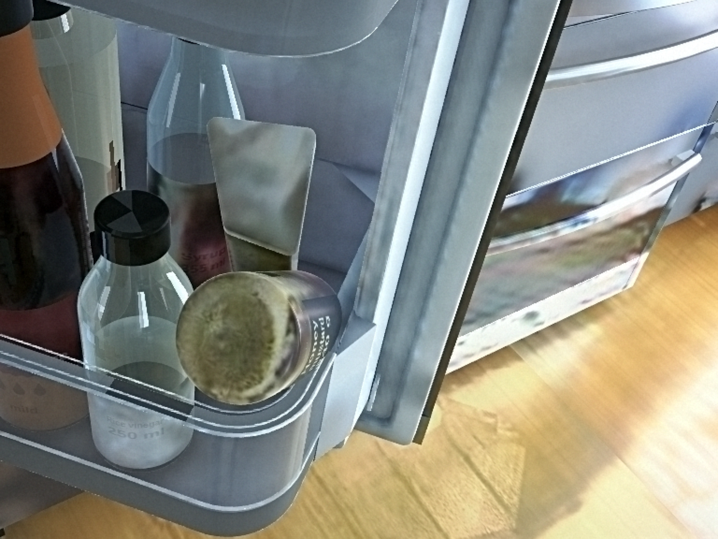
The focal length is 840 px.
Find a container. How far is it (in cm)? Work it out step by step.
Position in the image: (271, 181)
Opposite edges: (218, 194), (307, 194)
Size in pixels = 307 − 218 = 89 px
True size ≈ 4.3 cm
Depth = focal length × true size / size in pixels = 840 × 4.3 / 89 = 40.6 cm
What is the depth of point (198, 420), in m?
0.36
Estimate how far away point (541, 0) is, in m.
0.33
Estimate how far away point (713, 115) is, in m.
1.63
